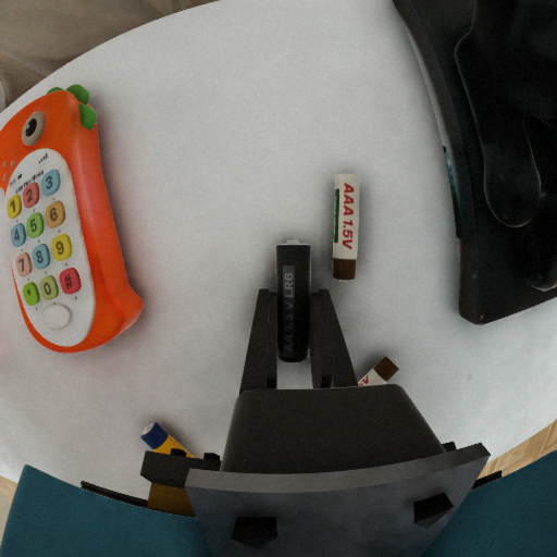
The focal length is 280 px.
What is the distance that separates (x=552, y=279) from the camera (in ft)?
0.284

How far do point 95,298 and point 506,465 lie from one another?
1686 millimetres

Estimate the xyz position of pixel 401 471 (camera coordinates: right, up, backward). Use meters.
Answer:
(0.010, -0.016, -0.018)

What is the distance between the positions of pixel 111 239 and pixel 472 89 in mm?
169

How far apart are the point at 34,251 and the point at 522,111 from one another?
0.693ft

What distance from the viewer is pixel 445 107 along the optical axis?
0.096 meters

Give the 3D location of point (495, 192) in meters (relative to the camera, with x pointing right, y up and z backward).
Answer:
(0.085, 0.034, -0.084)

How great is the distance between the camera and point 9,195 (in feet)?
0.292

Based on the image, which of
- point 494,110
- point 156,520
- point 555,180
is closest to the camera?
point 156,520

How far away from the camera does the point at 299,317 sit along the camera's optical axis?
110 millimetres

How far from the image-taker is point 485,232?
0.328 ft

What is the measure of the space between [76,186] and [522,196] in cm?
17.8

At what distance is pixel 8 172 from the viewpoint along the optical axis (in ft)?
0.289

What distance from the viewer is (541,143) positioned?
0.297 feet

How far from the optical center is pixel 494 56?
0.058 m

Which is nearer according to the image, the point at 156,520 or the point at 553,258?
the point at 156,520

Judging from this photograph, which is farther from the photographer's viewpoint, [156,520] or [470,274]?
[470,274]

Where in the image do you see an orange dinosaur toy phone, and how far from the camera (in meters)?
(76, 259), 0.095 meters

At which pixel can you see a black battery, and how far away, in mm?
(288,298), 109 mm

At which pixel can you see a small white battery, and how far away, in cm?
[347, 270], 11.1 cm
